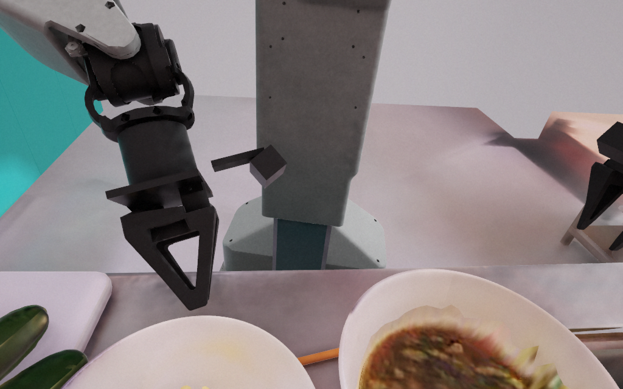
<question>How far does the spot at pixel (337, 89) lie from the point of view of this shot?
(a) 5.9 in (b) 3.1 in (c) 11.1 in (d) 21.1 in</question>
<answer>(d) 21.1 in</answer>
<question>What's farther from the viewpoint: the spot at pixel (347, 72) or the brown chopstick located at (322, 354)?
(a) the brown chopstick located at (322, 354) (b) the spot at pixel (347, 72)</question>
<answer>(b) the spot at pixel (347, 72)</answer>
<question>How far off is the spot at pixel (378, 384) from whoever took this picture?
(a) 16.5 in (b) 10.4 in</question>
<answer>(b) 10.4 in</answer>
